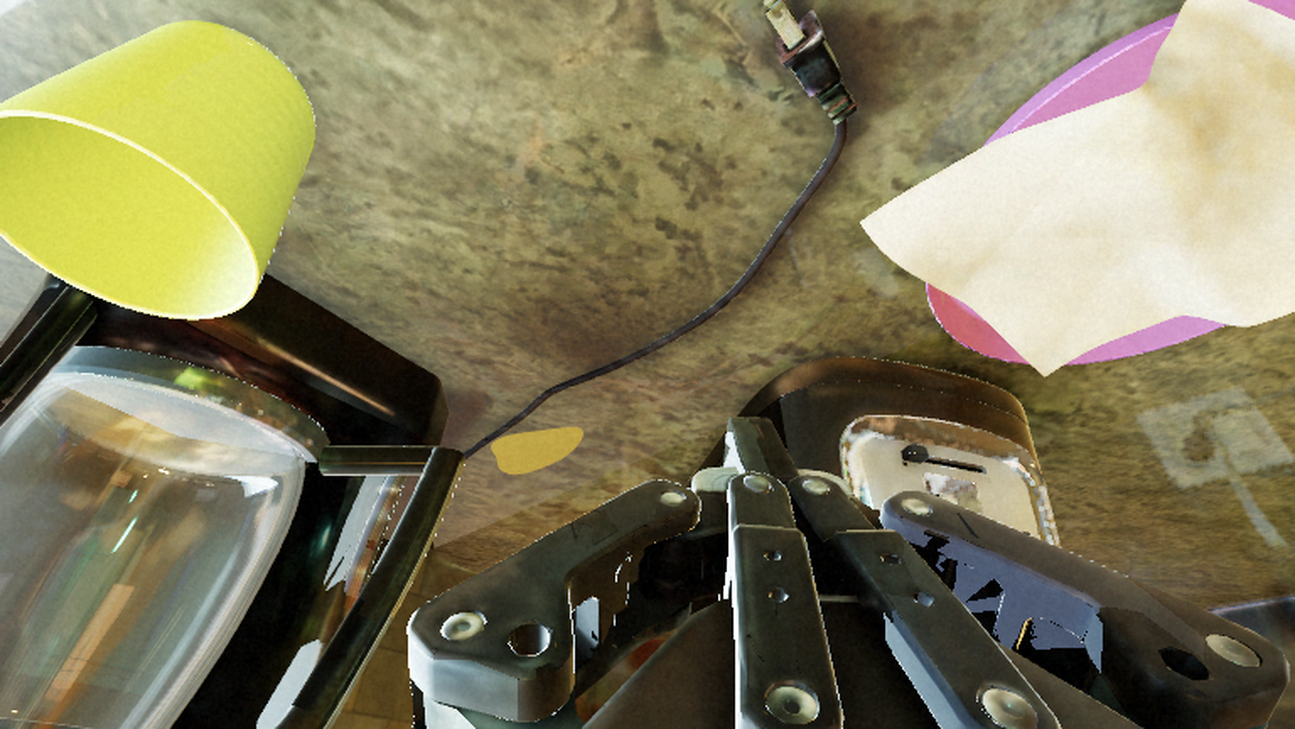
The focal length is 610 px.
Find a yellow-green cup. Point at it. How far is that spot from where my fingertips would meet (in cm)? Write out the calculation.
Where the fingertips would meet: at (745, 449), depth: about 17.3 cm
Yellow-green cup: at (161, 139), depth: about 16.6 cm
Ahead = object depth - fingertip depth = 16.6 - 17.3 = -0.7 cm
Right of the fingertips: about -16.0 cm
Down from the fingertips: about -8.6 cm
Total distance = sqrt(ahead^2 + right^2 + down^2) = sqrt((-0.7)^2 + (-16.0)^2 + (-8.6)^2) = 18.2 cm
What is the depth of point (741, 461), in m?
0.14
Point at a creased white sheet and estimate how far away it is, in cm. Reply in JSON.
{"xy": [1186, 162], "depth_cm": 21.7}
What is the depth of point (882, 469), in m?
0.32
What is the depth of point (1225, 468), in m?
0.45
